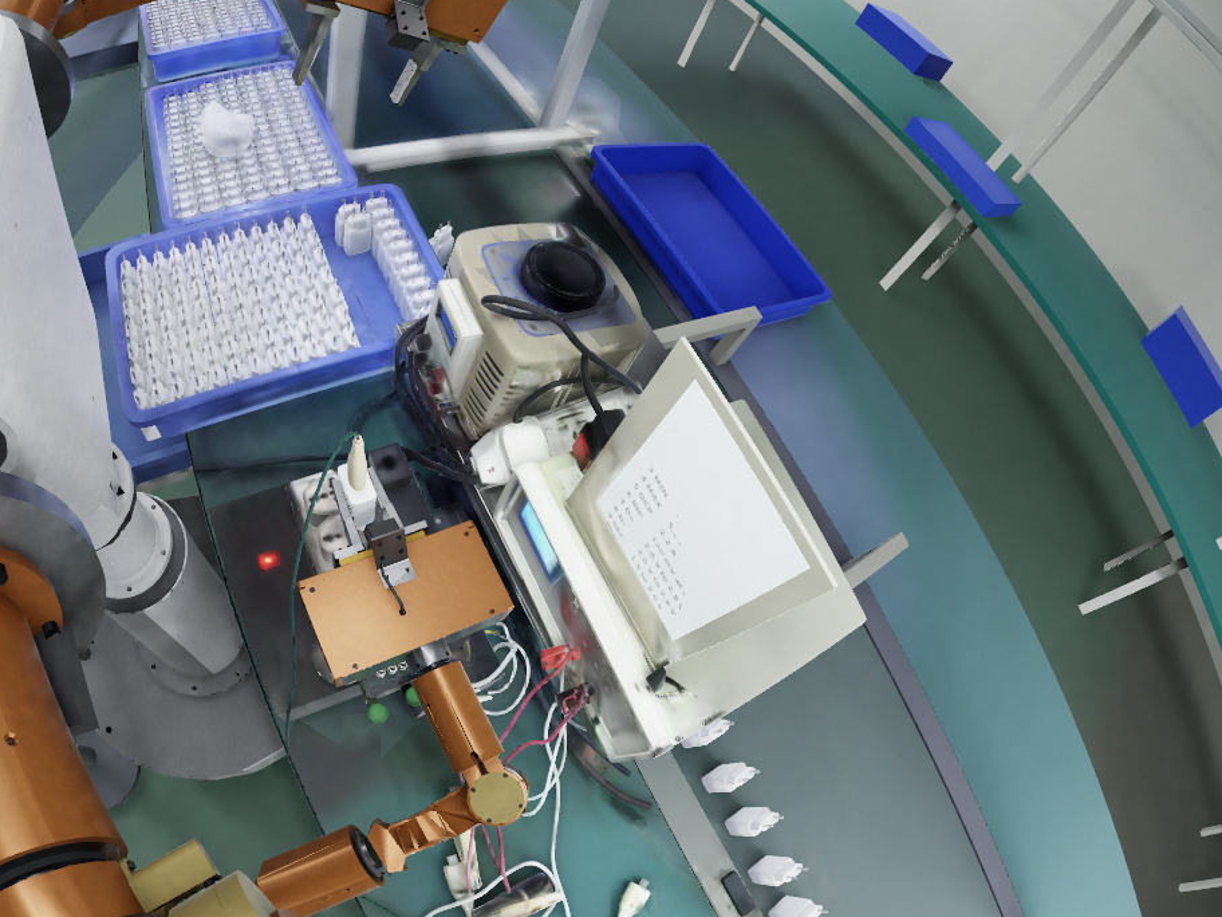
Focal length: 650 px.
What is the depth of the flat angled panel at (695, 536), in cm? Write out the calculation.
Physical span ≈ 17.6 cm
Endpoints: (626, 415), (748, 629)
Span in pixels = sqrt((748 - 626)^2 + (629 - 415)^2) = 246 px
Depth = focal length * physical span / span in pixels = 650 * 17.6 / 246 = 46.5 cm
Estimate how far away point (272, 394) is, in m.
0.818
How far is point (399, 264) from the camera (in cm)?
92.5
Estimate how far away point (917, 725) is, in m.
0.875
